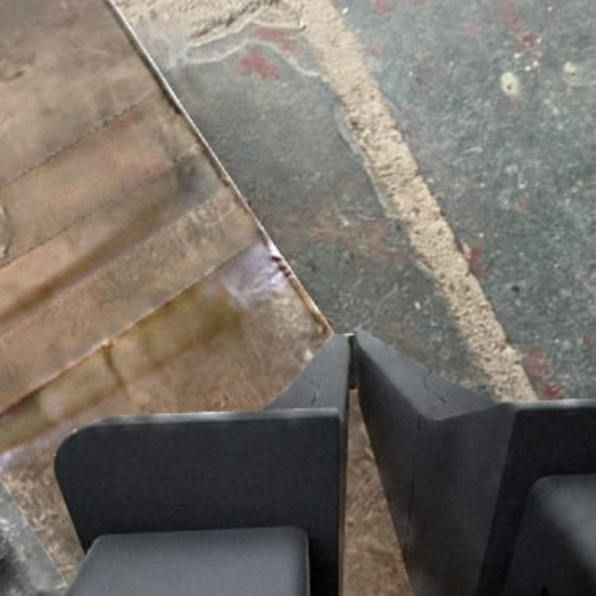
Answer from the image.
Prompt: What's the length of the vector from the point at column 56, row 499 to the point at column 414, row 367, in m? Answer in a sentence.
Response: A straight line from the point at column 56, row 499 to the point at column 414, row 367 would be 0.150 meters long.

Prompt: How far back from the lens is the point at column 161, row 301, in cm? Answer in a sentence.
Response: The camera is separated from the point at column 161, row 301 by 14.3 centimeters.

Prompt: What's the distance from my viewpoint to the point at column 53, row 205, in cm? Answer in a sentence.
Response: The point at column 53, row 205 lies at roughly 14.6 centimeters from the camera.

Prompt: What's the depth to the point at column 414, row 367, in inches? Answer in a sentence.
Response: Along the camera's viewing axis, the point at column 414, row 367 is 3.0 inches out.

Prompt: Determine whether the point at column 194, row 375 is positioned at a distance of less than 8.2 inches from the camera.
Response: yes

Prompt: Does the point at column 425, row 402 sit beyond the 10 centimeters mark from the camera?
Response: no

